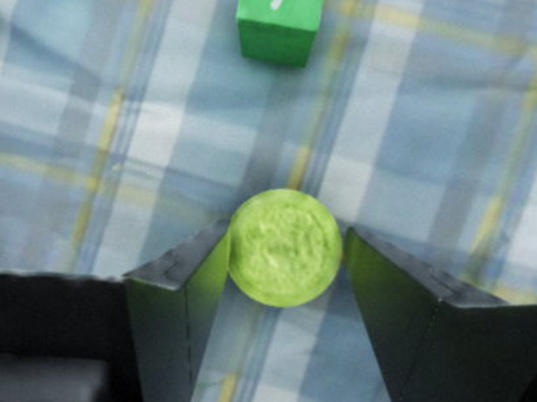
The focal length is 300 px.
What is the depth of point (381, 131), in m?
0.136
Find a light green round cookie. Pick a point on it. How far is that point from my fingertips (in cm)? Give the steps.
Where the fingertips would meet: at (284, 236), depth ≈ 11.4 cm
Light green round cookie: at (296, 236), depth ≈ 11.2 cm
Ahead = object depth − fingertip depth = 11.2 − 11.4 = -0.2 cm
Right of the fingertips ≈ 0.4 cm
Down from the fingertips ≈ 0.0 cm
Total distance = √(ahead² + right² + down²) = √((-0.2)² + 0.4² + 0.0²) = 0.4 cm
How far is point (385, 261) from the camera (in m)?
0.081
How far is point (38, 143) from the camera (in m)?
0.141
